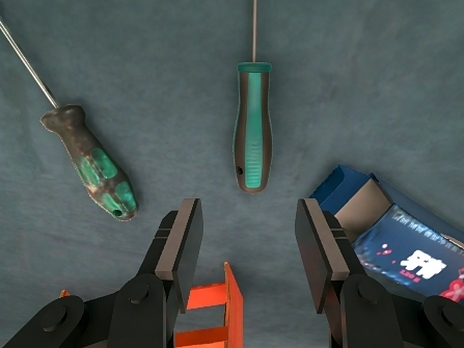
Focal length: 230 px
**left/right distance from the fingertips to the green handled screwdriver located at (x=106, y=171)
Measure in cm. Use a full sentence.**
Relative to the jaws, the side-to-side position of the green handled screwdriver located at (x=106, y=171) is 9.3 cm left.

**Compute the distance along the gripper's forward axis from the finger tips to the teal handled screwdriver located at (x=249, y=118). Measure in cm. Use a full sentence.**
The teal handled screwdriver located at (x=249, y=118) lies ahead of the gripper tips, along the gripper axis, by 4.7 cm.

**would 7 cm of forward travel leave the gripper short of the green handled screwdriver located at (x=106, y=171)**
no

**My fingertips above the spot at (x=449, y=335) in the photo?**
Yes.

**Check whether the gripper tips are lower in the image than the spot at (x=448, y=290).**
No.

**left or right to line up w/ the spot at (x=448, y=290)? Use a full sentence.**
To bring the tool in line with the spot at (x=448, y=290), nudge it right.

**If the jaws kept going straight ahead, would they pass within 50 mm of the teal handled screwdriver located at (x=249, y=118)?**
yes

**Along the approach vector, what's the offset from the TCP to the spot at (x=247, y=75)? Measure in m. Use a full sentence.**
The forward distance from the fingertips along the gripper's axis to the spot at (x=247, y=75) is 0.050 m.

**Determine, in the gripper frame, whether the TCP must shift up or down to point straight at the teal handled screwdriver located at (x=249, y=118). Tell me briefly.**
Go up.

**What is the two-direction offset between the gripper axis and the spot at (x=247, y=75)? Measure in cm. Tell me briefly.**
Move 0.1 cm left and 5.5 cm up.

